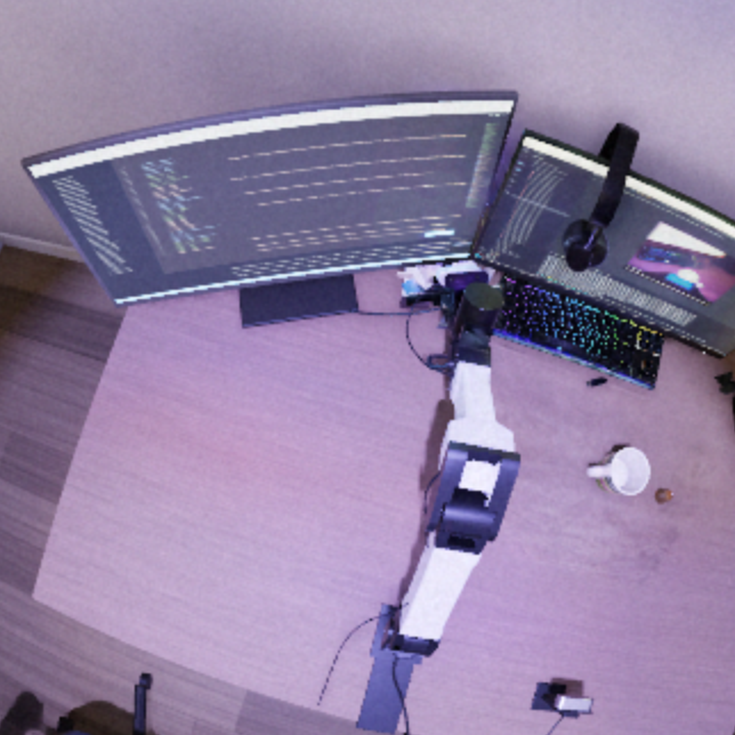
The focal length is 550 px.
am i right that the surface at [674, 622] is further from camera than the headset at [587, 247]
Yep
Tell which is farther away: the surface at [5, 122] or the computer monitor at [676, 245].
The surface at [5, 122]
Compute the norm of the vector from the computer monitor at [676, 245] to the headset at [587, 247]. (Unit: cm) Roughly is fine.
~15cm
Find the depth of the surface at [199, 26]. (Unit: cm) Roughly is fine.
~68cm
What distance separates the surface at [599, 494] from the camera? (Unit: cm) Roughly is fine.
~96cm
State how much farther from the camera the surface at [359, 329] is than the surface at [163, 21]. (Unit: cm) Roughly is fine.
~34cm
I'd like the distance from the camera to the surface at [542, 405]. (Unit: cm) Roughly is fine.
~100cm
